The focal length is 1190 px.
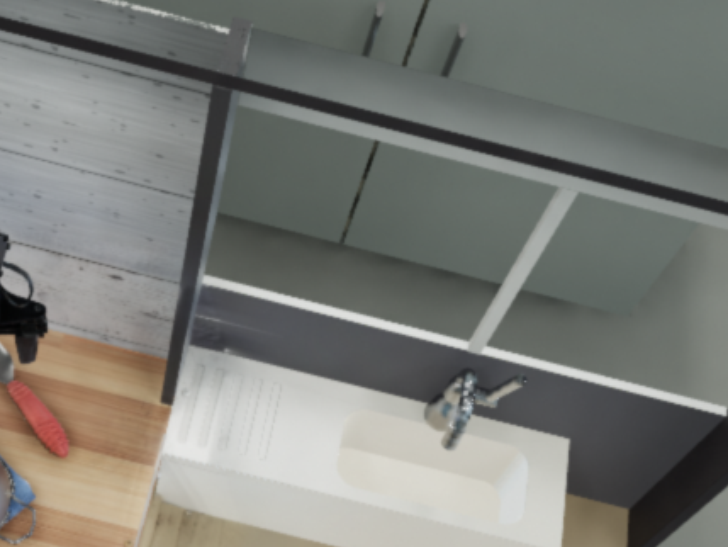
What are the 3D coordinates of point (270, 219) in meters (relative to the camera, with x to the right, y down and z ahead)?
(-0.139, -0.077, 1.771)

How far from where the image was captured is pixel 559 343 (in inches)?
72.06

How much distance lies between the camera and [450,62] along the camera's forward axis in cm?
145.7

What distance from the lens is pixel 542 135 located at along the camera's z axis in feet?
2.616

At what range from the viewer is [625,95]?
4.913 ft

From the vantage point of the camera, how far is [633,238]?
5.561ft

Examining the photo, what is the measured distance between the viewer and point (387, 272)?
6.023 feet

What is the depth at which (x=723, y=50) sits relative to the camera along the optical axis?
4.681 ft

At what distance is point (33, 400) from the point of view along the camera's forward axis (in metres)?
0.991

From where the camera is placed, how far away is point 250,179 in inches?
67.16

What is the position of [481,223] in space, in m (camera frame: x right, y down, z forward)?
(0.160, -0.067, 1.713)

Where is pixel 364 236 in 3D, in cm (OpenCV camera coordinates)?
(-0.3, -5.1, 177.2)
